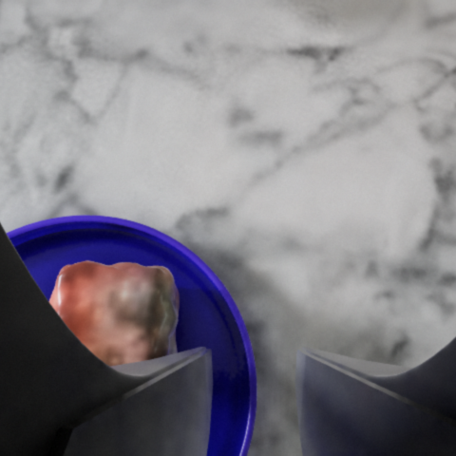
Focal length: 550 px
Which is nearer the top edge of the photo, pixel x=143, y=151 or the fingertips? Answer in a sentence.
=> Pixel x=143, y=151 is nearer the top of the photo than the fingertips.
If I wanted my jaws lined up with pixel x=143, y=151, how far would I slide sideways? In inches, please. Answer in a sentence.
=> To line the gripper up with pixel x=143, y=151, it needs to move 1.2 inches to the left.
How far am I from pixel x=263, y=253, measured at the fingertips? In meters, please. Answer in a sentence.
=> Measured at the fingertips, my distance to pixel x=263, y=253 is 0.033 meters.
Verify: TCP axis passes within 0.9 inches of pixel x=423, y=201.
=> No.
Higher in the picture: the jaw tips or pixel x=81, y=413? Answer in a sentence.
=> The jaw tips are higher in the picture.
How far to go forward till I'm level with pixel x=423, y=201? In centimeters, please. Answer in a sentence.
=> The fingertips would draw level with pixel x=423, y=201 after a forward move of 4.3 centimeters.
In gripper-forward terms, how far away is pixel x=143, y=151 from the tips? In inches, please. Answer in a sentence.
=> In the gripper's forward direction, the gap from the tips to pixel x=143, y=151 measures 2.1 inches.
